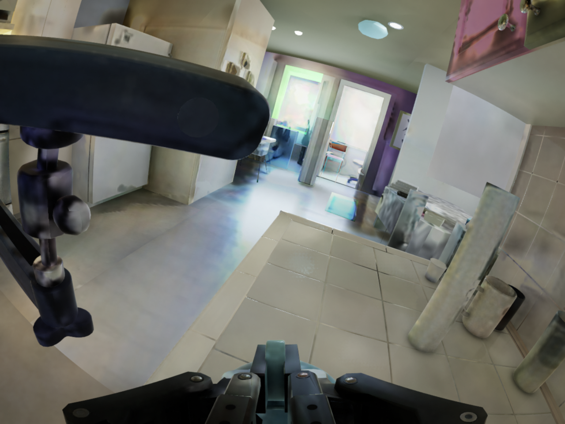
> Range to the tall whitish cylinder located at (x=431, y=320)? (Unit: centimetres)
34.7
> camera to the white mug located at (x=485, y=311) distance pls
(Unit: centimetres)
39.9
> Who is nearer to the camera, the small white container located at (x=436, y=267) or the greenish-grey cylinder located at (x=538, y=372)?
greenish-grey cylinder
